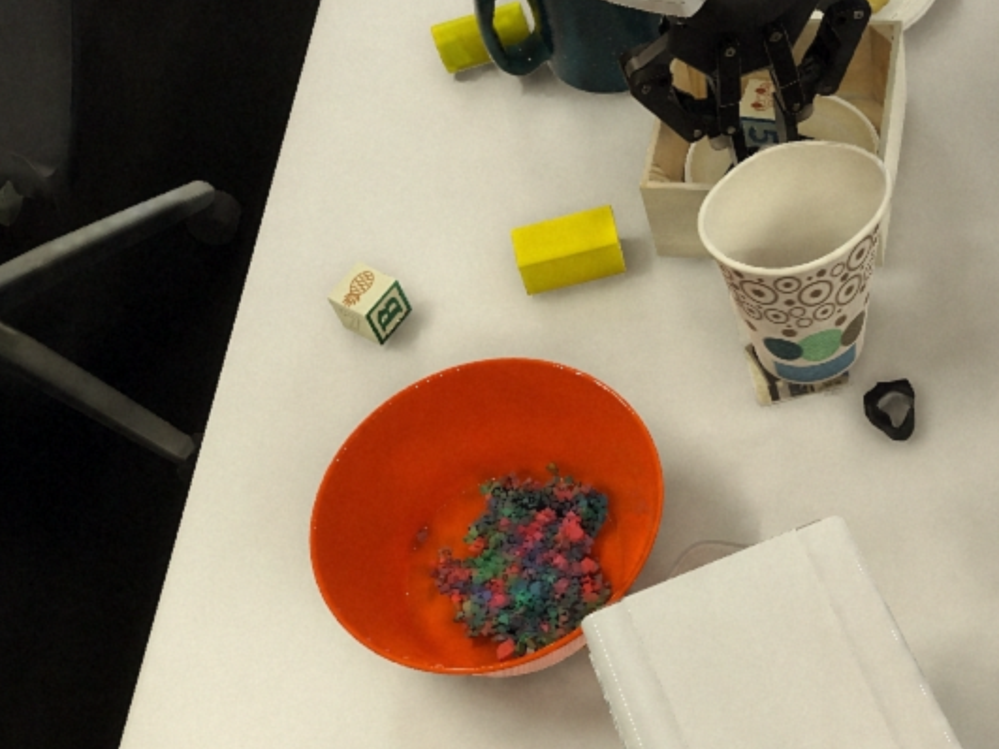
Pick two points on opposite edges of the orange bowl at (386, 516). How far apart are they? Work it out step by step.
Real span ≈ 17.5 cm
Endpoints: (380, 656), (590, 376)
Apparent span = sqrt((590 - 380)^2 + (656 - 376)^2) = 350 px
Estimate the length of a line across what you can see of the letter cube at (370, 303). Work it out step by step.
Real span ≈ 4.2 cm
Endpoints: (342, 278), (398, 327)
Apparent span = sqrt((398 - 342)^2 + (327 - 278)^2) = 74 px
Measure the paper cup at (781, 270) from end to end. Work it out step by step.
Real span ≈ 12.5 cm
Endpoints: (764, 366), (806, 141)
Apparent span = sqrt((806 - 764)^2 + (366 - 141)^2) = 229 px
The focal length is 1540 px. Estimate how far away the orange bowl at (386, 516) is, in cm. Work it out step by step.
Depth = focal length * real span / apparent span = 1540 * 17.5 / 350 = 77.0 cm
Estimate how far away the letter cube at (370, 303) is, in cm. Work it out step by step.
Depth = focal length * real span / apparent span = 1540 * 4.2 / 74 = 87.4 cm
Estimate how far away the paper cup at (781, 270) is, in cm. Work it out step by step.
Depth = focal length * real span / apparent span = 1540 * 12.5 / 229 = 84.1 cm
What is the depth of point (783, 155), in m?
0.779
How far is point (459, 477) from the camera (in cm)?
82.8
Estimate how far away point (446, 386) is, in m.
0.798
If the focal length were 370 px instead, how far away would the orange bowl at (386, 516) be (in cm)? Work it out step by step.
Depth = focal length * real span / apparent span = 370 * 17.5 / 350 = 18.5 cm
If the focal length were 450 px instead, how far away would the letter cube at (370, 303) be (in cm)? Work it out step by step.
Depth = focal length * real span / apparent span = 450 * 4.2 / 74 = 25.5 cm
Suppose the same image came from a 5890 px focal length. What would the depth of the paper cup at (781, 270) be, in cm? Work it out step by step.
Depth = focal length * real span / apparent span = 5890 * 12.5 / 229 = 321.5 cm
